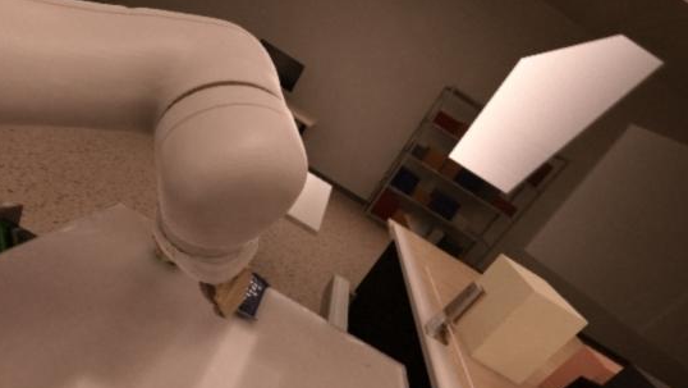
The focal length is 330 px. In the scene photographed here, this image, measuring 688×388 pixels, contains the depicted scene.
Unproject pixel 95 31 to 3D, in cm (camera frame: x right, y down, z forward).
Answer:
(-11.1, -7.2, 14.0)

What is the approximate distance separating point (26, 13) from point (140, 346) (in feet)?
1.203

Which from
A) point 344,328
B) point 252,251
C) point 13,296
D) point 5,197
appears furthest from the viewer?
point 5,197

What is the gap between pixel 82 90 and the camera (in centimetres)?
13.9

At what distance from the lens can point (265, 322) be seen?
516 mm

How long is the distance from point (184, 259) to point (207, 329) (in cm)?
23.8

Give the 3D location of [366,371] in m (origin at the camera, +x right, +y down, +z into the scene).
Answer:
(0.034, 0.304, 0.554)

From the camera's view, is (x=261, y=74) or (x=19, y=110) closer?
(x=19, y=110)

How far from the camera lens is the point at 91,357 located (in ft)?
1.062

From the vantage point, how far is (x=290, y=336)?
52.3 centimetres

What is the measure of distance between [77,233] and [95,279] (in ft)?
0.311

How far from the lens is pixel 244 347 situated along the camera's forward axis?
45.0 cm

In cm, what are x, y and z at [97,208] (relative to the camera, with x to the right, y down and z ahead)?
(-138.6, 8.0, 172.8)

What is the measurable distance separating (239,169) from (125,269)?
420 millimetres

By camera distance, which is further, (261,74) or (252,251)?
(252,251)

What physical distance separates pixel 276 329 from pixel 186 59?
459 millimetres

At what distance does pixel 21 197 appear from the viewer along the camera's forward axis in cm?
148.7

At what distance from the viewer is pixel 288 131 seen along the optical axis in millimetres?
164

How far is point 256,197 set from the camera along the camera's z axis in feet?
0.535

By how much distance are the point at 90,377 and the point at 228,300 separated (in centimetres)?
15.8

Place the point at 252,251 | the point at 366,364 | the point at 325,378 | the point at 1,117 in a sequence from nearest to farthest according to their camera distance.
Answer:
the point at 1,117, the point at 252,251, the point at 325,378, the point at 366,364

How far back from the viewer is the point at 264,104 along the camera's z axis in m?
0.161
